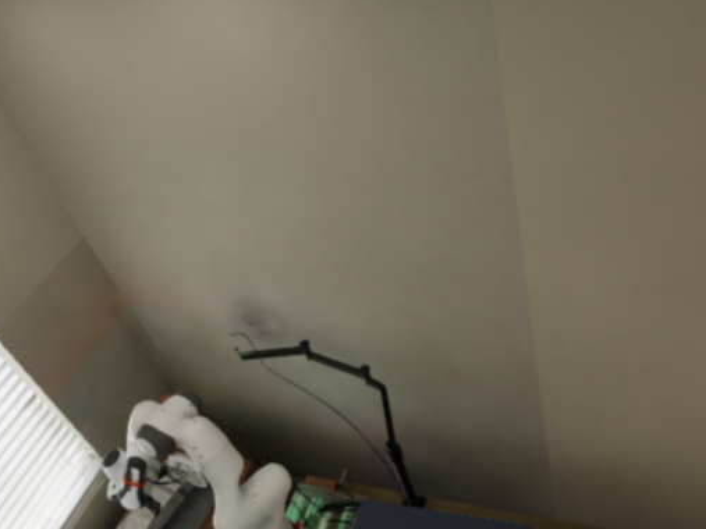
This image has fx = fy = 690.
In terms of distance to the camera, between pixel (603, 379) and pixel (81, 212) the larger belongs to pixel (81, 212).
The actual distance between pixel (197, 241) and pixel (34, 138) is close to 0.61 m.
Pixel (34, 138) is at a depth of 2.18 m.
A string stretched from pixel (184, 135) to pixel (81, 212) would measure 0.67 m.
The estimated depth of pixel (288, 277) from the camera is 2.21 m.
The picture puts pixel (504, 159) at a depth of 1.62 m.
